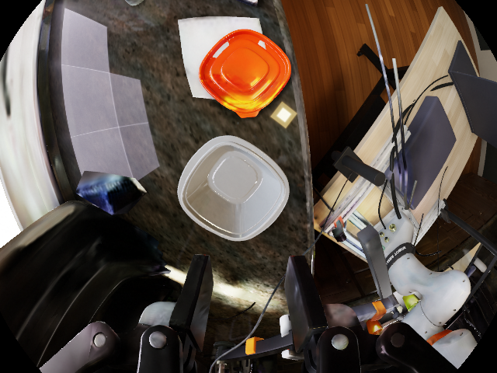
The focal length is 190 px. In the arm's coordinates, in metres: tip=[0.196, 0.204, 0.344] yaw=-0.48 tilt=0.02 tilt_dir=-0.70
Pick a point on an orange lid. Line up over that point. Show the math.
Orange lid: at (255, 71)
Spot straight below the gripper: (246, 153)
Gap right in the picture ~ 0.016 m
Gap up in the picture ~ 0.153 m
Picture right, in the arm's axes = (cos(yaw), sin(yaw)) = (cos(-0.48), sin(-0.48)) = (0.887, -0.462)
Picture up, in the arm's axes = (-sin(yaw), cos(yaw)) = (0.462, 0.887)
Move = gap right * picture right + gap up * picture up = 0.016 * (0.887, -0.462) + 0.153 * (0.462, 0.887) = (0.085, 0.128) m
New position = tip + move = (0.196, 0.204) + (0.085, 0.128) = (0.281, 0.332) m
Length of the move = sqrt(0.085**2 + 0.128**2) = 0.154 m
Lined up before the move (within 0.02 m)? 0.154 >= 0.02, so no
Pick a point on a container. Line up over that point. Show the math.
Container: at (224, 189)
Spot straight below the gripper: (246, 153)
Gap right in the picture ~ -0.046 m
Gap up in the picture ~ -0.081 m
Picture right, in the arm's axes = (cos(yaw), sin(yaw)) = (cos(-0.48), sin(-0.48)) = (0.887, -0.462)
Picture up, in the arm's axes = (-sin(yaw), cos(yaw)) = (0.462, 0.887)
Move = gap right * picture right + gap up * picture up = -0.046 * (0.887, -0.462) + (-0.081) * (0.462, 0.887) = (-0.078, -0.051) m
New position = tip + move = (0.196, 0.204) + (-0.078, -0.051) = (0.118, 0.153) m
Length of the move = sqrt((-0.078)**2 + (-0.051)**2) = 0.093 m
Lined up before the move (within 0.02 m)? 0.093 >= 0.02, so no
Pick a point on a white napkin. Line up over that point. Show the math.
White napkin: at (192, 50)
Spot straight below the gripper: (246, 153)
Gap right in the picture ~ -0.103 m
Gap up in the picture ~ 0.204 m
Picture right, in the arm's axes = (cos(yaw), sin(yaw)) = (cos(-0.48), sin(-0.48)) = (0.887, -0.462)
Picture up, in the arm's axes = (-sin(yaw), cos(yaw)) = (0.462, 0.887)
Move = gap right * picture right + gap up * picture up = -0.103 * (0.887, -0.462) + 0.204 * (0.462, 0.887) = (0.003, 0.229) m
New position = tip + move = (0.196, 0.204) + (0.003, 0.229) = (0.199, 0.433) m
Length of the move = sqrt(0.003**2 + 0.229**2) = 0.229 m
Lined up before the move (within 0.02 m)? 0.229 >= 0.02, so no
